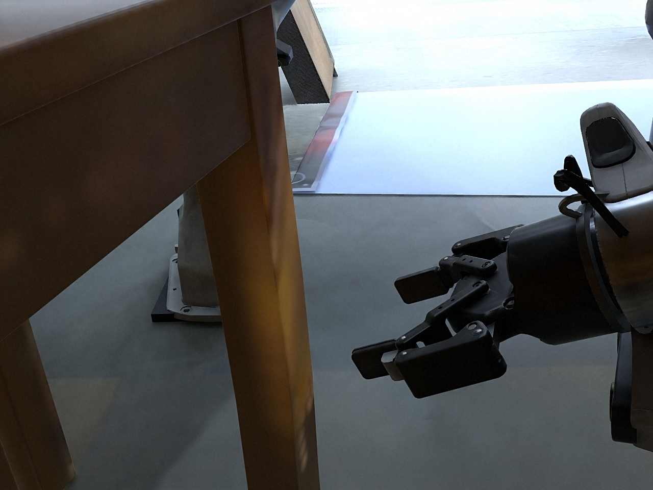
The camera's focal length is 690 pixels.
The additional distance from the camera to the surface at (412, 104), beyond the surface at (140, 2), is 54 inches.
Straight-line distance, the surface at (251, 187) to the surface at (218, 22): 4 inches.
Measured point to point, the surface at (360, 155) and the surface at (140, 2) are 44 inches apart.
